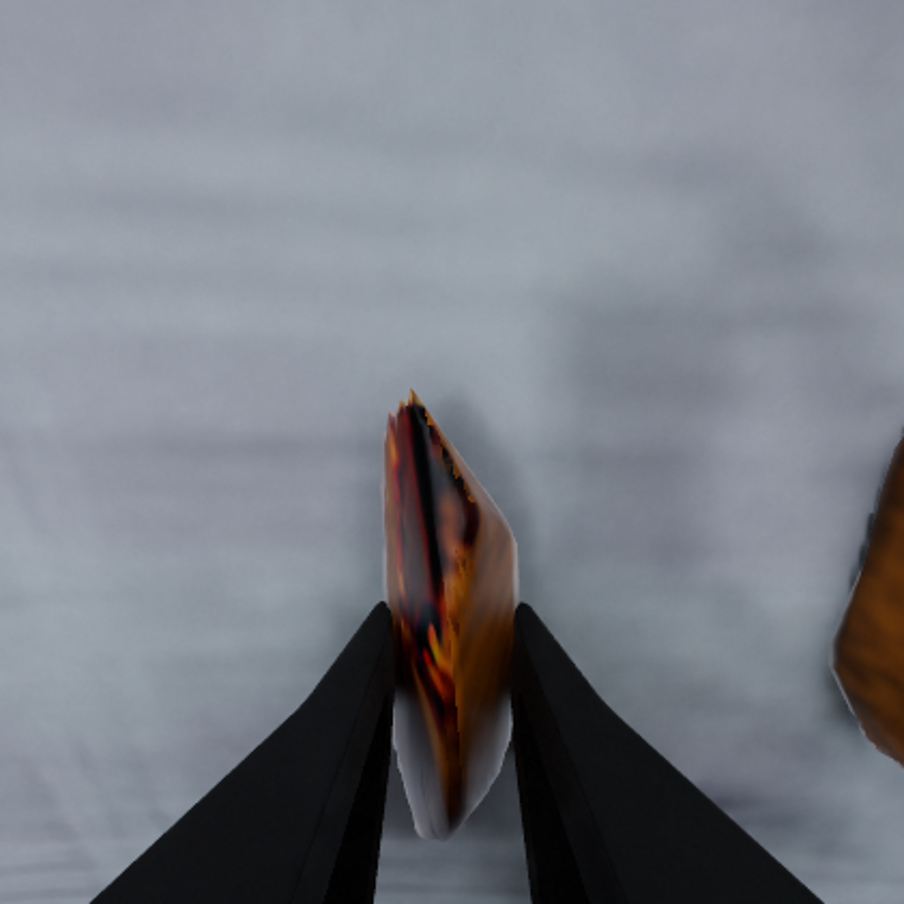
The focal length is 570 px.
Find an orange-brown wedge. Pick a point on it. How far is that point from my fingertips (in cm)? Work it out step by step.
Where the fingertips would meet: pixel (452, 630), depth ≈ 10.7 cm
Orange-brown wedge: pixel (469, 686), depth ≈ 7.8 cm
Ahead = object depth - fingertip depth = 7.8 - 10.7 = -2.9 cm
Right of the fingertips ≈ 0.2 cm
Down from the fingertips ≈ -0.4 cm
Total distance = sqrt(ahead^2 + right^2 + down^2) = sqrt((-2.9)^2 + 0.2^2 + (-0.4)^2) = 2.9 cm
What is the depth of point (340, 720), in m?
0.07
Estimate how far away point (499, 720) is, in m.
0.10
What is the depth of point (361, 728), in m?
0.07
